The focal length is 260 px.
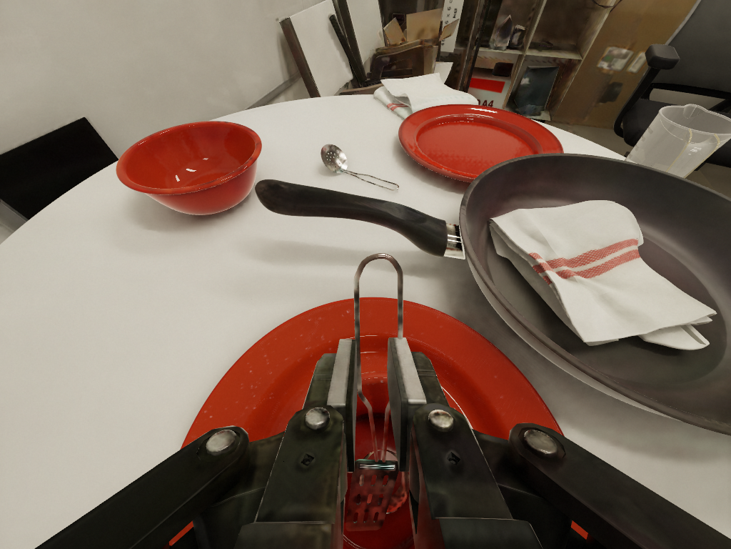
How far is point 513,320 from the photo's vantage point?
0.20 m

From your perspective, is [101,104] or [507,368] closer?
[507,368]

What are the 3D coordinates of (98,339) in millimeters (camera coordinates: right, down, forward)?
(-246, 60, 244)

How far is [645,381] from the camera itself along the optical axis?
0.22m

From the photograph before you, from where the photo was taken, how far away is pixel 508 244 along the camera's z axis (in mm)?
288

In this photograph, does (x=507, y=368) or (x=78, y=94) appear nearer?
(x=507, y=368)

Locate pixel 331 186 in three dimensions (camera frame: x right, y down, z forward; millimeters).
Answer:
(-50, -128, 387)

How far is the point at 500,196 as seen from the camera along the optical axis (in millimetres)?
337

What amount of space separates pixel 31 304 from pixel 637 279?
1.949 ft

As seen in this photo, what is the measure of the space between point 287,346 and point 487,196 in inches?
11.16

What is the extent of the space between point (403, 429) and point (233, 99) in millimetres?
1092

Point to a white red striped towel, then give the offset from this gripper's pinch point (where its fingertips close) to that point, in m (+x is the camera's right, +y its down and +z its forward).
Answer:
(604, 244), offset (0.237, -0.065, 0.162)

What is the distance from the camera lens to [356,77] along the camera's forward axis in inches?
54.20

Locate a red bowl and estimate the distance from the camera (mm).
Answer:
[184,176], 382 mm

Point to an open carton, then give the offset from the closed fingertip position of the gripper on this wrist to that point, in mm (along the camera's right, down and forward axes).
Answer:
[428,26], offset (319, -1299, 1243)

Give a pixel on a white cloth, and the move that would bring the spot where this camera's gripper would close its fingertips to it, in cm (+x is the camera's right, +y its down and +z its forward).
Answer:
(425, 89), offset (12.6, -42.9, 46.2)

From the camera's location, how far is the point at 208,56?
74.3 centimetres

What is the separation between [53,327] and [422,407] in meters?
0.36

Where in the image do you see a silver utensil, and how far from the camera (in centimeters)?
[378,490], 13.2 centimeters

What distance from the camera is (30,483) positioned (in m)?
0.18

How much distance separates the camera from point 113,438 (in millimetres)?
197

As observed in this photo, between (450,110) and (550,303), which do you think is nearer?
(550,303)
